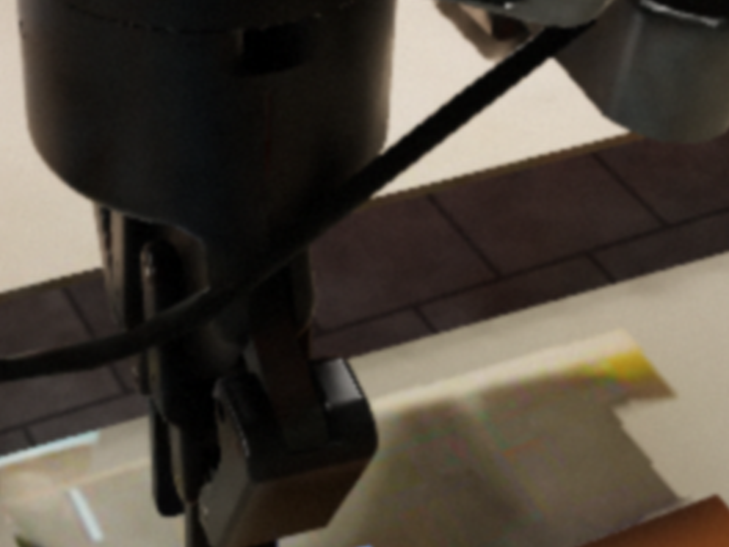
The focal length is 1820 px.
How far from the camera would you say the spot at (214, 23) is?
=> 31.9 cm
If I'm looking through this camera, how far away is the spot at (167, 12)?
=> 31.7 cm
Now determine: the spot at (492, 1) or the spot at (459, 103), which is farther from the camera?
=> the spot at (459, 103)
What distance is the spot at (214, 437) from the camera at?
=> 45.3 cm
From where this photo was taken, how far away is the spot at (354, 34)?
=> 33.7 cm
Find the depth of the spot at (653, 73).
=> 33.6 cm
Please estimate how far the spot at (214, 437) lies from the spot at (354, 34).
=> 14.8 cm
